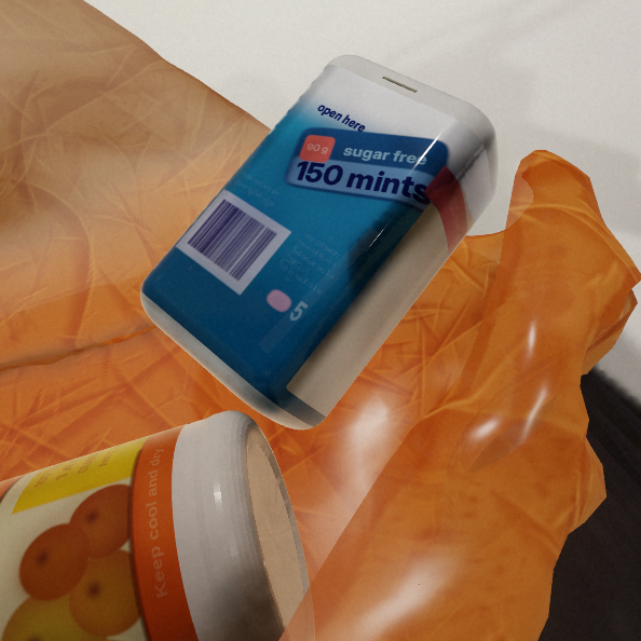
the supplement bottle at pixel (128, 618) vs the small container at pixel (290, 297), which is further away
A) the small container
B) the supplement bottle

A)

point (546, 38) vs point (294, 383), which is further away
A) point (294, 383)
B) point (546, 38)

B)

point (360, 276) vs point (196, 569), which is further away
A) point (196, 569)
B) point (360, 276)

B)

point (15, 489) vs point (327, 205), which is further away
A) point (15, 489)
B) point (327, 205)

B)

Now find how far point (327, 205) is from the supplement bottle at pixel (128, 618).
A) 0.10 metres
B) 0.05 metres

A)

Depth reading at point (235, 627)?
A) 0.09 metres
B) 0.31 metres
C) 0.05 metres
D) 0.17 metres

A)

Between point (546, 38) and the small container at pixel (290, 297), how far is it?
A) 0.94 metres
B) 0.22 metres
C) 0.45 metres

B)

